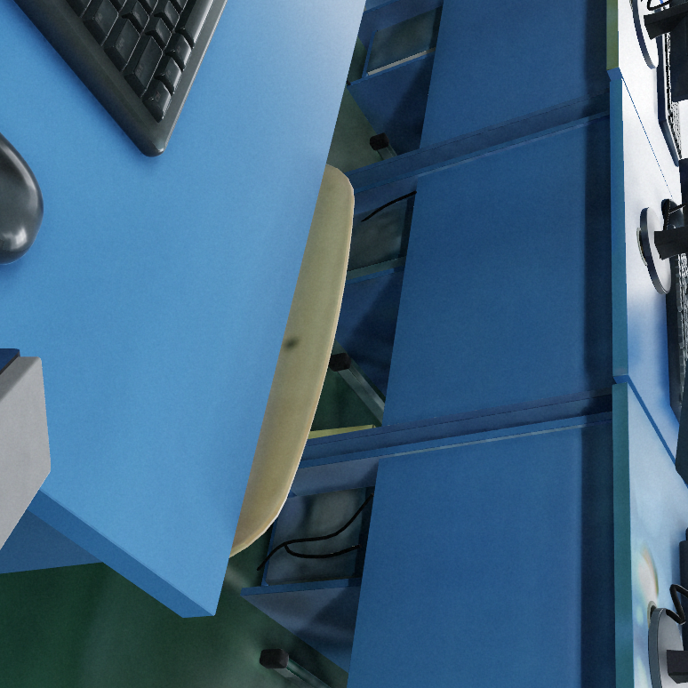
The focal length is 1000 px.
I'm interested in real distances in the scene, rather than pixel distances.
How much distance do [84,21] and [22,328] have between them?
0.181 meters

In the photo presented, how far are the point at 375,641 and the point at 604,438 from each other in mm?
485

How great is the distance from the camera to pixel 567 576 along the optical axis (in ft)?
4.857

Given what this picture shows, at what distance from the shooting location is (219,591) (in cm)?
59.0

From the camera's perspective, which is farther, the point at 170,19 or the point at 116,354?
the point at 170,19

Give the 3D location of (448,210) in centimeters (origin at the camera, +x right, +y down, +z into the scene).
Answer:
(21.6, -27.7, 207.5)

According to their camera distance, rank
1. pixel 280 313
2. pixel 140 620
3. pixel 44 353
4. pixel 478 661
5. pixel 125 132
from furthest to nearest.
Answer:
pixel 140 620 → pixel 478 661 → pixel 280 313 → pixel 125 132 → pixel 44 353

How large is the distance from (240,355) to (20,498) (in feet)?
1.738

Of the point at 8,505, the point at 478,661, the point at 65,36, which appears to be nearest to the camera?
the point at 8,505

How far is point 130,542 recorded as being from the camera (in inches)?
20.99

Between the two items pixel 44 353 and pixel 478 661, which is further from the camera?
pixel 478 661

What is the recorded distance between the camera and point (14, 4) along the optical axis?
537 mm

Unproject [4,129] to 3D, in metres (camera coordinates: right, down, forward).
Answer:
(-0.175, -0.111, 0.513)

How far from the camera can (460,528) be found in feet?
5.329

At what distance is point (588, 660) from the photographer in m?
1.391

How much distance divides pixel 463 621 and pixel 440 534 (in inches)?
6.34

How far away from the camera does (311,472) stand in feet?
6.163

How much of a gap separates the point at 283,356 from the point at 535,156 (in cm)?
143.3

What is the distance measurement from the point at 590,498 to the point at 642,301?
37.8 centimetres

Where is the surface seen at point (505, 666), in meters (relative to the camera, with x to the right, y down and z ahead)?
(0.234, 0.467, 1.447)

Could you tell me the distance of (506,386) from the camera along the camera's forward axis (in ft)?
5.656

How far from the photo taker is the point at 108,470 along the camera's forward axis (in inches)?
20.86

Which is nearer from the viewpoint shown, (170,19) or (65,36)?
(65,36)
